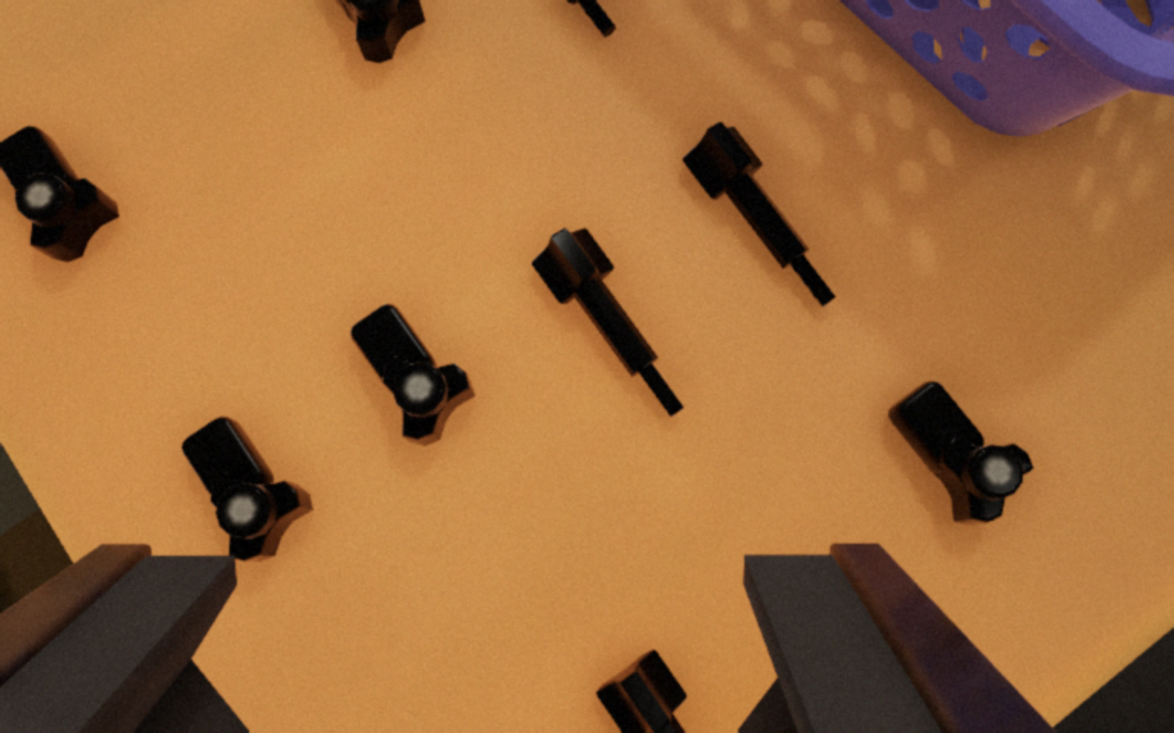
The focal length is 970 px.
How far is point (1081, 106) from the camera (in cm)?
19.6
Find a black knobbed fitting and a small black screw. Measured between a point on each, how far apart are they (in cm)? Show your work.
Black knobbed fitting: at (969, 490), depth ≈ 19.7 cm
Small black screw: at (560, 269), depth ≈ 21.1 cm
Offset across the image ≈ 9.6 cm
Depth offset = 21.1 - 19.7 = 1.4 cm
Straight-line distance = √(offset across the image² + depth offset²) = √(9.6² + 1.4²) = 9.7 cm
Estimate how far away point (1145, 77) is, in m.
0.16
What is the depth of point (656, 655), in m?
0.20
